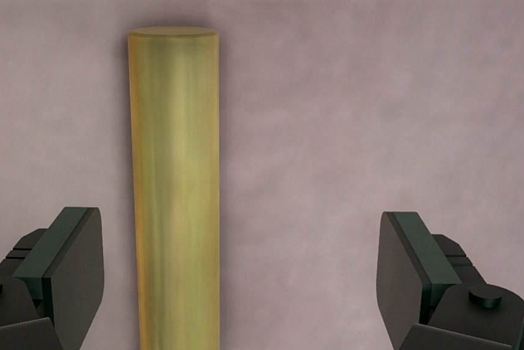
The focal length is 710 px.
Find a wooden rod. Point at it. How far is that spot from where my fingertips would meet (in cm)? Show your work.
Where the fingertips would meet: pixel (239, 253), depth ≈ 15.4 cm
Wooden rod: pixel (178, 197), depth ≈ 20.2 cm
Forward = object depth − fingertip depth = 20.2 − 15.4 = 4.8 cm
Right of the fingertips ≈ -1.8 cm
Down from the fingertips ≈ -1.1 cm
Total distance = √(forward² + right² + down²) = √(4.8² + (-1.8)² + (-1.1)²) = 5.2 cm
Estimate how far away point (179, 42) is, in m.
0.19
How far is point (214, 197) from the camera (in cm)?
21.0
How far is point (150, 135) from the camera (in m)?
0.20
